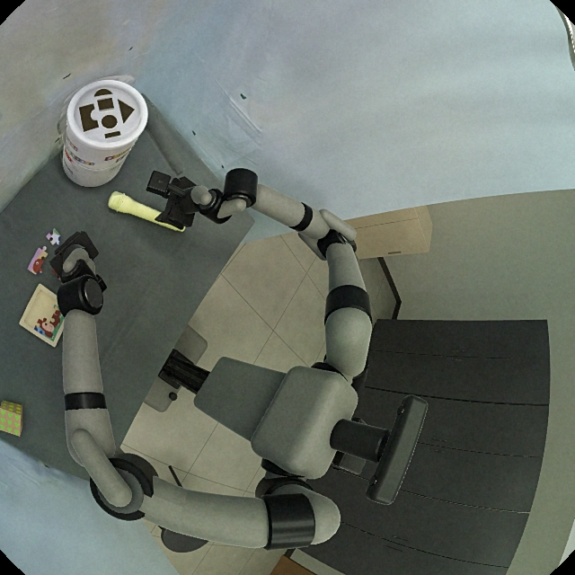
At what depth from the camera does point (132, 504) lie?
0.21m

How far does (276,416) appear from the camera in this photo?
438 mm

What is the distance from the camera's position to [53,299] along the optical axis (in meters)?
0.46

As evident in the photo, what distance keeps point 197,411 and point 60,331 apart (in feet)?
4.00

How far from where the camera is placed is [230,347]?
1.70 metres

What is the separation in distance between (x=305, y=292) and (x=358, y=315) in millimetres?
1831

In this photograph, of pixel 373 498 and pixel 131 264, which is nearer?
pixel 373 498

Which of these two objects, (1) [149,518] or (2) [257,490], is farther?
(2) [257,490]

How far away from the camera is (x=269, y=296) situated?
6.469 ft

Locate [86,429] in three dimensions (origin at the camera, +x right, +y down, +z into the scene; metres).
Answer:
(-0.250, 0.176, 0.235)

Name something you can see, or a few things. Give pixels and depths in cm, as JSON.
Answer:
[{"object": "white round container", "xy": [87, 162], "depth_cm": 41.2}, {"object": "wooden puzzle board", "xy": [48, 298], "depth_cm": 45.0}, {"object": "cube", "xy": [13, 410], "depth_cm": 32.3}]

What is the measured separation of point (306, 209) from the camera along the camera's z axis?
56.2 cm

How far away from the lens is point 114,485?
0.657 ft

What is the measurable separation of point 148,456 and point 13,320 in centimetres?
125.1

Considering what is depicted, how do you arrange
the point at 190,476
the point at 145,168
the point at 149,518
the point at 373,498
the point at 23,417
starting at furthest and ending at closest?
the point at 190,476, the point at 145,168, the point at 23,417, the point at 373,498, the point at 149,518

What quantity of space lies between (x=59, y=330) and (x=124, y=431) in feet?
1.05

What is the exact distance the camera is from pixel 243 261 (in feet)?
5.91

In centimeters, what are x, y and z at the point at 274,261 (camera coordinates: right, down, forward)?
(-9.8, -19.3, 201.7)
